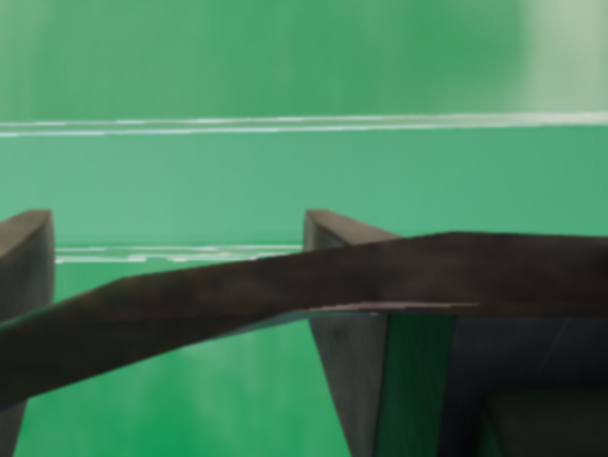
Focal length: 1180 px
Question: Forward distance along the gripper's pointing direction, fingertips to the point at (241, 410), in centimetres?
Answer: About 5.9 cm along the axis.

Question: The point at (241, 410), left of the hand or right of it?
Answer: Right!

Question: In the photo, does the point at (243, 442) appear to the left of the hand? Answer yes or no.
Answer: no

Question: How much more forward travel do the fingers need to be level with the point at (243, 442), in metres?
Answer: 0.054 m or so.

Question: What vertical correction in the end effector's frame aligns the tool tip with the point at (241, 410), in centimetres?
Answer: Move the gripper 8.5 cm down.

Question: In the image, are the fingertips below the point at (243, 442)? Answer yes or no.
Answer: No.

